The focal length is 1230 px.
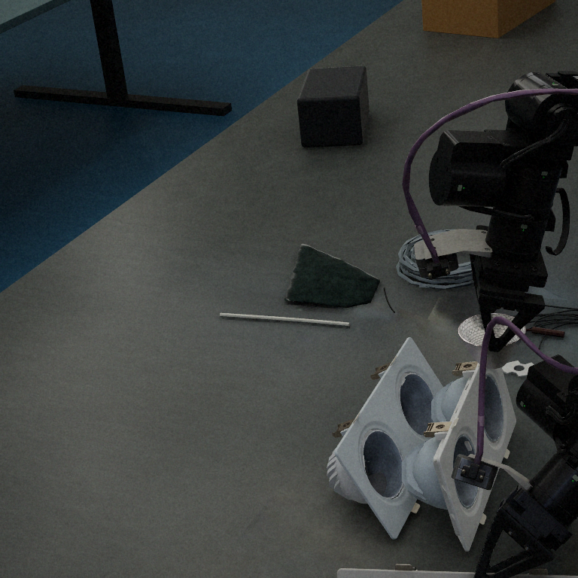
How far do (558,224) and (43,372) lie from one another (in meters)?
0.923

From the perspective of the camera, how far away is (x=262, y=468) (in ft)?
5.291

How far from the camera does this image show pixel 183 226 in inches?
90.56

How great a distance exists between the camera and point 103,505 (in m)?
1.577

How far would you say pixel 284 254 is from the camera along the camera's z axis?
2156 mm

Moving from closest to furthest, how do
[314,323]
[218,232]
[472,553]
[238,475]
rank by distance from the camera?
[472,553], [238,475], [314,323], [218,232]

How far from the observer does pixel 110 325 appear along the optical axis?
1.994 metres

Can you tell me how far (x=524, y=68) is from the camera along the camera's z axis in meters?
2.889

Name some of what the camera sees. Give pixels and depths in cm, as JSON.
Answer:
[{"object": "black box", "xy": [343, 89], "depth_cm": 255.2}, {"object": "dark green rag", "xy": [354, 287], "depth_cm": 199.3}]

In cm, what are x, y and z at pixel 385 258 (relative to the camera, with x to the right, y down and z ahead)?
(16.6, -5.2, 210.4)

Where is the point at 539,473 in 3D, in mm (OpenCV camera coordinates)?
(247, 182, 1213)

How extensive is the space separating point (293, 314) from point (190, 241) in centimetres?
35.7

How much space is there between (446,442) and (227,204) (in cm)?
108.0

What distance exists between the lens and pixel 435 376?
1.638 m

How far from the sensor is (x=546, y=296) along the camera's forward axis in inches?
76.20

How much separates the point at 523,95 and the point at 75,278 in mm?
1229

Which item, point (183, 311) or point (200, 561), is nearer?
point (200, 561)
